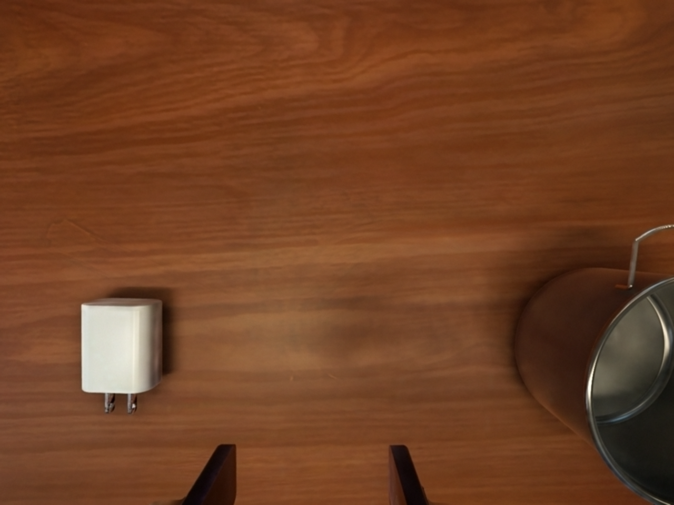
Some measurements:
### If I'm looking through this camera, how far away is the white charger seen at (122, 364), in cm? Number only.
18.8

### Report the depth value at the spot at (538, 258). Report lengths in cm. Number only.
20.7

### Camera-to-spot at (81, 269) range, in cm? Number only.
21.0

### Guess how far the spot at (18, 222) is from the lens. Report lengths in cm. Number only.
21.0

